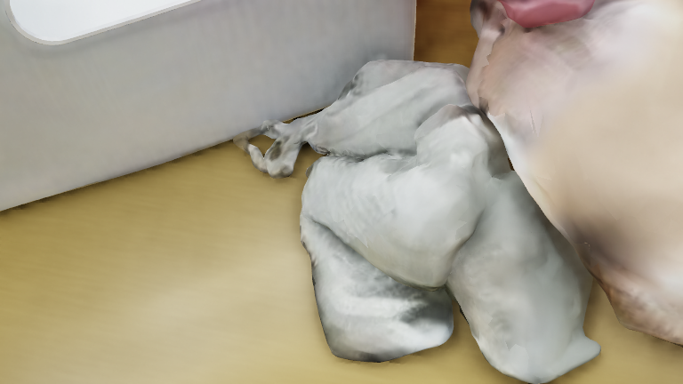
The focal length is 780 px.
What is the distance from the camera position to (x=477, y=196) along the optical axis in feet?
1.04

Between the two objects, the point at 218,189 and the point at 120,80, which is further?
the point at 218,189

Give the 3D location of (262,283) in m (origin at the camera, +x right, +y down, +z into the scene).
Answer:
(-0.036, 0.042, 0.362)

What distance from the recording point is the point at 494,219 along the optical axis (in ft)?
1.05

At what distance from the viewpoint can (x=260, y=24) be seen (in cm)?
36.5

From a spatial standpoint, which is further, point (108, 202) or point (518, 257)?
point (108, 202)

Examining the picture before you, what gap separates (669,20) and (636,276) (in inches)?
4.10

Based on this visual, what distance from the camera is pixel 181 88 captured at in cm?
37.7

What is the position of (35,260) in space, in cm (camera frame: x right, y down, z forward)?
(-15.1, 3.4, 38.7)

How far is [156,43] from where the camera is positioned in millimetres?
351

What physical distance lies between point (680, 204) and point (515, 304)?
0.234 feet

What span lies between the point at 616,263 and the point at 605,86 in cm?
6.7

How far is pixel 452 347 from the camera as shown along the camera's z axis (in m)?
0.33

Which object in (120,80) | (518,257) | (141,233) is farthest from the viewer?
(141,233)

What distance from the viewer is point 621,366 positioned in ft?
1.03

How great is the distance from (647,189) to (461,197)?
0.224ft

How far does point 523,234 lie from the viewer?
1.038 feet
